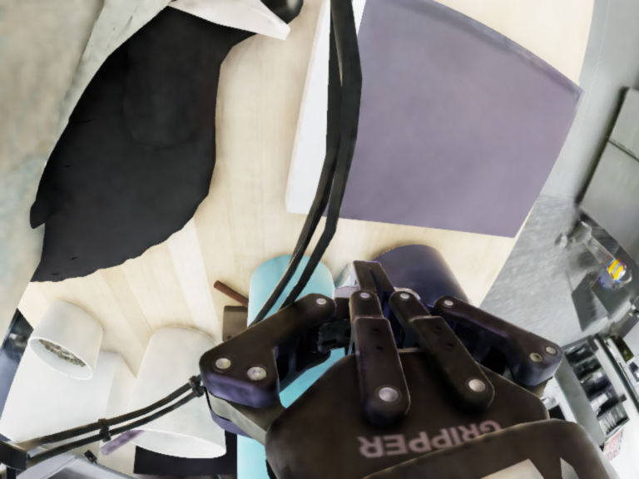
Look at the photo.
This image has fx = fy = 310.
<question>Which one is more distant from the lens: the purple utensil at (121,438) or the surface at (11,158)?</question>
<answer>the purple utensil at (121,438)</answer>
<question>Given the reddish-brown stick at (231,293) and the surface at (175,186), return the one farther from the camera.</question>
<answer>the reddish-brown stick at (231,293)</answer>
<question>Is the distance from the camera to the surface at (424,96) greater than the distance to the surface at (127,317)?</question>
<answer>no</answer>
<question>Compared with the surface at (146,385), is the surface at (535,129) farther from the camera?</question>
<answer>no</answer>
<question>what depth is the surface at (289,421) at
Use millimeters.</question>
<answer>65 millimetres</answer>
